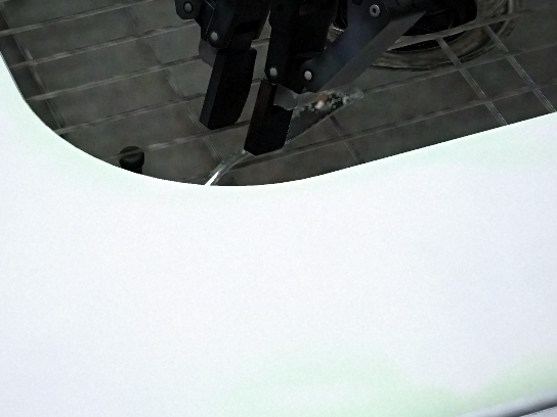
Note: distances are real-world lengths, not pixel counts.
Prompt: how far between the point at (491,323) and the point at (411,189)
Response: About 57 millimeters.

Prompt: What depth does the camera see the point at (544,189) at?
Response: About 574 millimeters.

Prompt: Length of the straight line joining the point at (471,70) and the point at (544,189)?
Response: About 438 millimeters.

Prompt: I'd like to know which is nearer the camera: the point at (92,319) or the point at (471,70).
Response: The point at (92,319).

Prompt: Where along the depth axis is the point at (411,189), counting from the camera?
Response: About 573 millimeters.

Prompt: Range to the point at (480,404)?
Response: About 513 millimeters.

Prompt: Checking: how far is the point at (491,323) from my camera right now?
Response: About 534 millimeters.

